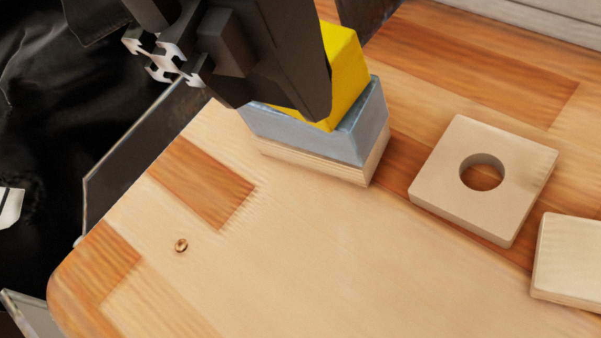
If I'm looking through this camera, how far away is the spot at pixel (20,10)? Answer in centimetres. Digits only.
40
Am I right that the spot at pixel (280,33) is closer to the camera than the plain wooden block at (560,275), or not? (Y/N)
Y
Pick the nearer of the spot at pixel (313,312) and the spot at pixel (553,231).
spot at pixel (553,231)
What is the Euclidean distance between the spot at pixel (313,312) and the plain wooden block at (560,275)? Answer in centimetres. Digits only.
9
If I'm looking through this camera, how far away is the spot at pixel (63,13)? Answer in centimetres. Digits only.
36
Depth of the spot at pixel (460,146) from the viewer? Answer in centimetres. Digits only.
20
